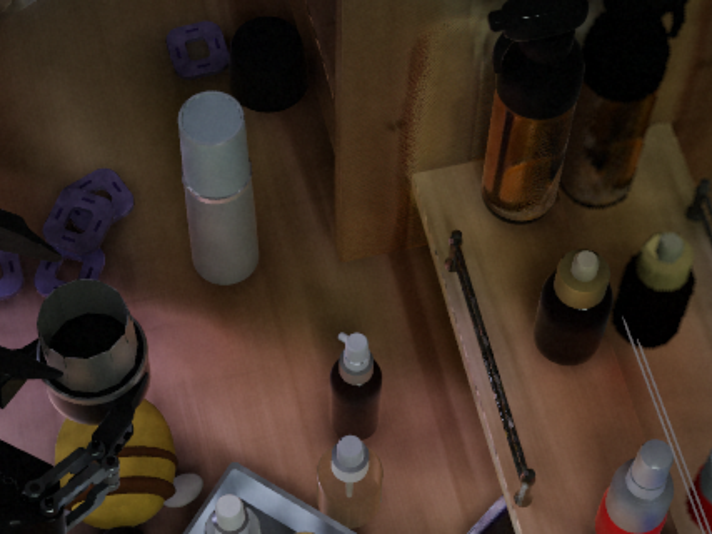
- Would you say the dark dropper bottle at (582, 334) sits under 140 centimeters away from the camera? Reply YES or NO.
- YES
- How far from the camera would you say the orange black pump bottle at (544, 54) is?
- Approximately 98.5 centimeters
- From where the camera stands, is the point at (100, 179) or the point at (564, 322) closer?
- The point at (564, 322)
